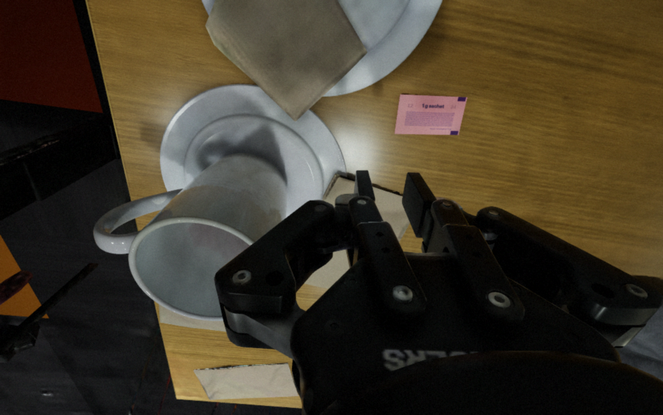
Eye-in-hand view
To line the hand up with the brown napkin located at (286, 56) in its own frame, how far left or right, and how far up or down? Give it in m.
To center the brown napkin located at (286, 56) on the tool axis, the gripper moves 0.070 m to the left and 0.065 m up.

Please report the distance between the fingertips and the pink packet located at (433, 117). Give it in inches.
5.0 in from the fingertips.

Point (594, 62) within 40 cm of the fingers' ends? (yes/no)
yes

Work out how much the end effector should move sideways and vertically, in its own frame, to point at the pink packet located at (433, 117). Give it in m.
In the gripper's frame, pointing the fingers straight at the pink packet located at (433, 117) calls for a shift of 0.059 m to the right and 0.015 m up.

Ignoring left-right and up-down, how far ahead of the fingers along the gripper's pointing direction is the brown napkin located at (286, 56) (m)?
Approx. 0.098 m.

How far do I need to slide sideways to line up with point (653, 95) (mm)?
Roughly 254 mm to the right.

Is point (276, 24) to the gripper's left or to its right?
My answer: left.

